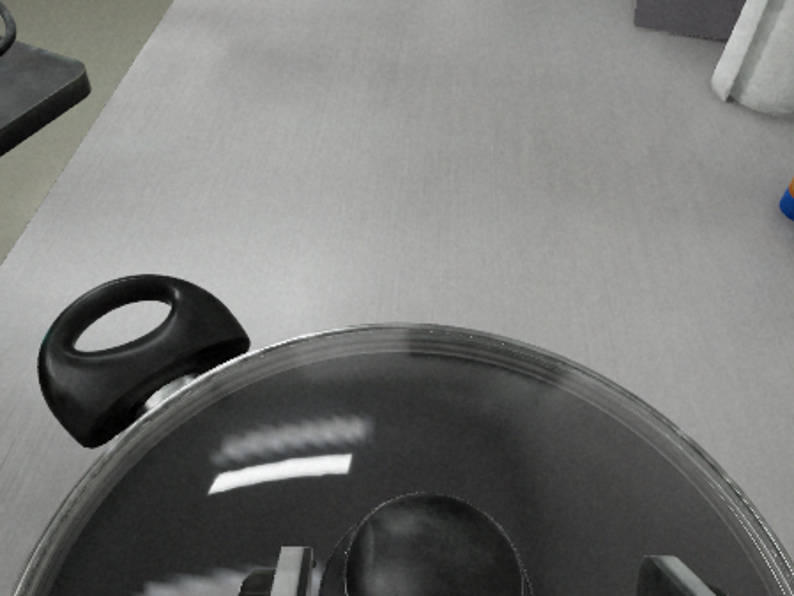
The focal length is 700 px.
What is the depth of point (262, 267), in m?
0.468
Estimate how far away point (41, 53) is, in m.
0.585
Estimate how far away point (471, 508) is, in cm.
18.7
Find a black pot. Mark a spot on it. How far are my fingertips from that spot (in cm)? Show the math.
Where the fingertips would meet: at (468, 572), depth ≈ 16.3 cm
Black pot: at (101, 395), depth ≈ 26.5 cm
Forward = object depth - fingertip depth = 26.5 - 16.3 = 10.2 cm
Right of the fingertips ≈ -12.6 cm
Down from the fingertips ≈ -3.5 cm
Total distance = sqrt(forward^2 + right^2 + down^2) = sqrt(10.2^2 + (-12.6)^2 + (-3.5)^2) = 16.6 cm
